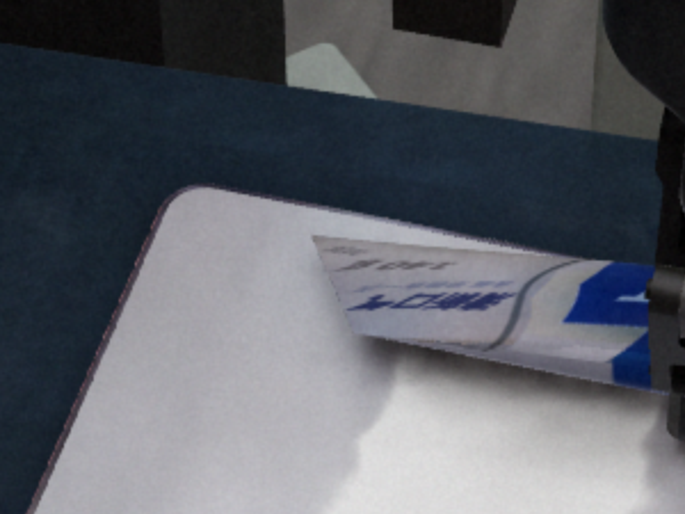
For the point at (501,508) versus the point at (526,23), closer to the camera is the point at (501,508).
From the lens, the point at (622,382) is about 84.2 cm away.
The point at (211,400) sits 86.3 cm from the camera.
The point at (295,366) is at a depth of 87.0 cm.
